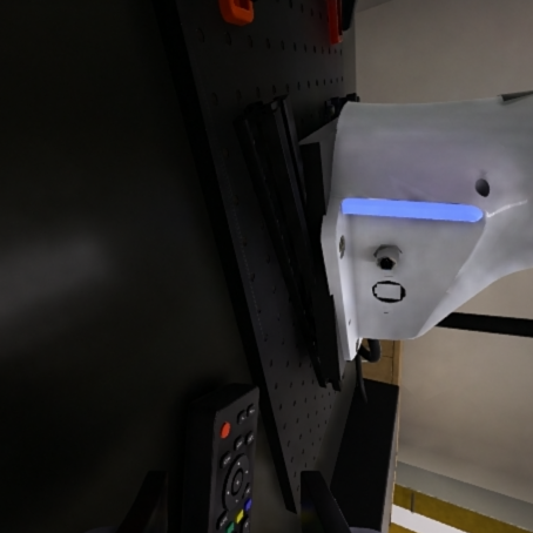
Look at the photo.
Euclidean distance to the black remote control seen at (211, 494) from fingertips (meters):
0.047
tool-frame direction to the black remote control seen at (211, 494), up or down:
down
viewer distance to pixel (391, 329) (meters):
0.262
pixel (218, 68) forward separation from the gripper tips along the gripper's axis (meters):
0.021
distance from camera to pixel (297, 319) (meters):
0.278
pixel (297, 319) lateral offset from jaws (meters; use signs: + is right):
+0.056
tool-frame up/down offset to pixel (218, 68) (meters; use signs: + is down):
-0.189
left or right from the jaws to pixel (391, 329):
right
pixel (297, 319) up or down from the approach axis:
up
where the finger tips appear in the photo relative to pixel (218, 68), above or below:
below
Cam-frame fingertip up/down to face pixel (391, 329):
up
